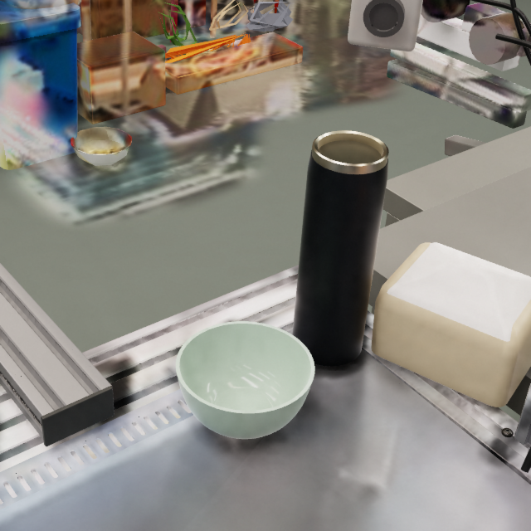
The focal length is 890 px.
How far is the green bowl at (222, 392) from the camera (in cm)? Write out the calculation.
Physical size ≈ 10.4 cm
Edge pixels: (178, 379), (312, 379)
Apparent size = 312 − 178 = 134 px
Depth = focal length × physical size / apparent size = 890 × 10.4 / 134 = 69.1 cm
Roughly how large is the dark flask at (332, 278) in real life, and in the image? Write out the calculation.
Physical size ≈ 20.7 cm
Edge pixels: (320, 365), (353, 131)
Apparent size = √((353 − 320)² + (365 − 131)²) = 236 px
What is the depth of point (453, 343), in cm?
73.3
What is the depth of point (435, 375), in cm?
76.4
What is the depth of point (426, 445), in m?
0.71
